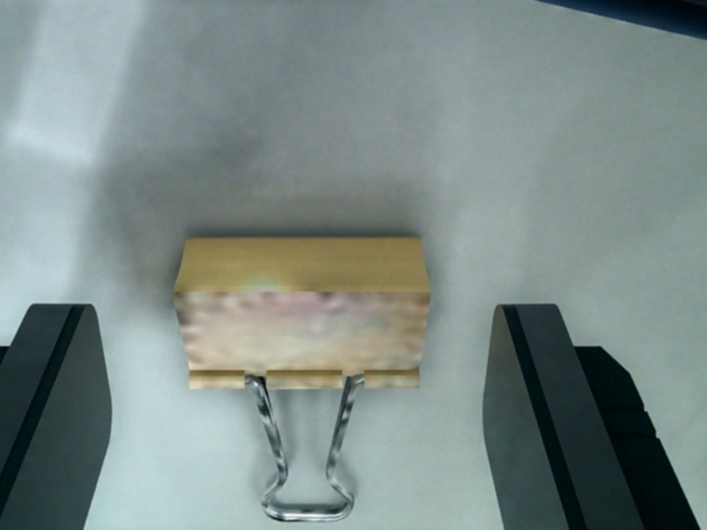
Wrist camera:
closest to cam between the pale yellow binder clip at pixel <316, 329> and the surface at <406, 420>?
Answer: It looks like the pale yellow binder clip at pixel <316, 329> is nearer.
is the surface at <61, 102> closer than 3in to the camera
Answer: nope
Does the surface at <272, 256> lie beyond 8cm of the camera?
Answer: yep
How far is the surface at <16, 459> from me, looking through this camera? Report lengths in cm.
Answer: Roughly 8.6cm from the viewpoint.
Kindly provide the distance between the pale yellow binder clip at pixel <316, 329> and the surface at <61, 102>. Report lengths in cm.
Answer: About 4.3cm.
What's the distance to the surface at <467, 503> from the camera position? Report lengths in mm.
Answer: Maybe 154mm.
